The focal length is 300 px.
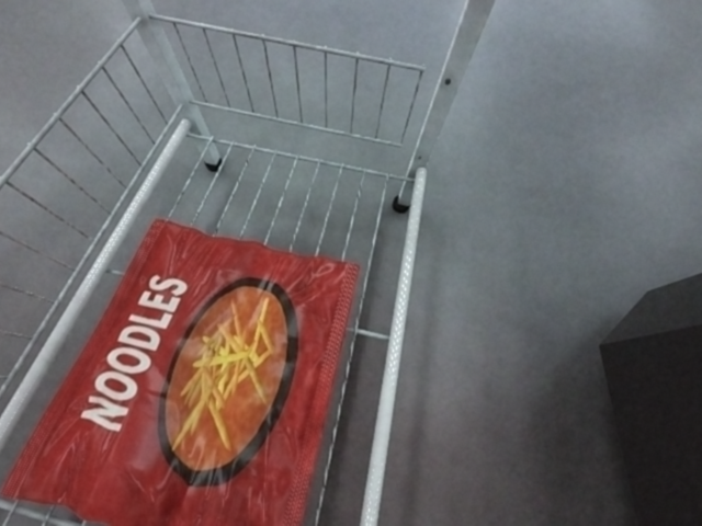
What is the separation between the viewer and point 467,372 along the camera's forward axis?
0.311 metres

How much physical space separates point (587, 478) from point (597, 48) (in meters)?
0.664

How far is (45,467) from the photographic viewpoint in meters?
0.175

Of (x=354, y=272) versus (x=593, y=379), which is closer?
(x=354, y=272)

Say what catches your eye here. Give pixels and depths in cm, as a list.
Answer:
- red noodle packet (185, 437): 17.7 cm
- white wire rack (428, 139): 28.1 cm

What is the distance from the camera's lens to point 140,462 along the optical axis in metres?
0.171

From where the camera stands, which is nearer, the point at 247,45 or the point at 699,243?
the point at 699,243

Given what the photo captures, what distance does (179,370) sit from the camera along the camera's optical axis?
191 mm

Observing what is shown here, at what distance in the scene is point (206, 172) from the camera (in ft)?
1.262

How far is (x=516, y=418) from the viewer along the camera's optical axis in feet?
0.975

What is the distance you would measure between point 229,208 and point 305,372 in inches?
9.59

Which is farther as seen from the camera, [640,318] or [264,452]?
[640,318]

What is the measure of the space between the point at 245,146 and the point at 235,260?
0.151 meters

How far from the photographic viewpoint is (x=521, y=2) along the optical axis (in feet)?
1.973

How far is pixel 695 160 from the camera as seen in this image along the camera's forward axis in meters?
0.457

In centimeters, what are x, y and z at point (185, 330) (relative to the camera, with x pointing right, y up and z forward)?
(-11.3, -4.6, 20.2)

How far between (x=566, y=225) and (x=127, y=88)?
0.638 meters

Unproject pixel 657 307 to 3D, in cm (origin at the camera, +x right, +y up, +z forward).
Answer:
(26.0, -3.7, 27.5)
